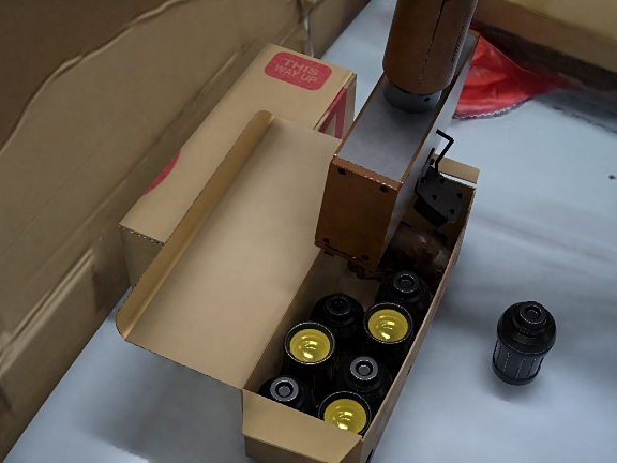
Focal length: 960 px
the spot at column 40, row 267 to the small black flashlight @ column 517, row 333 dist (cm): 31.9
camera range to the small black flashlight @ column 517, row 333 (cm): 64.1
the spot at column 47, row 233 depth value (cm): 63.0
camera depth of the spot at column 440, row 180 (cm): 65.5
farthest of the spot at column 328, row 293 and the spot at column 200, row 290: spot at column 328, row 293
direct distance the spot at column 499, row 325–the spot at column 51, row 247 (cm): 30.5
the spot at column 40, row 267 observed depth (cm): 63.1
